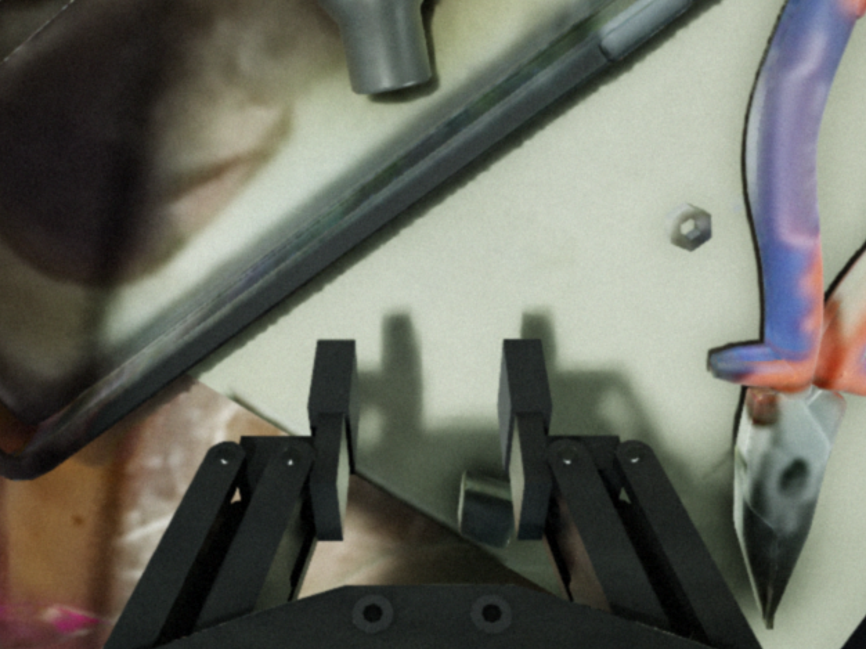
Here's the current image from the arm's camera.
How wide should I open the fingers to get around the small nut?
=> A grasp on the small nut requires a jaw opening of about 1.2cm.
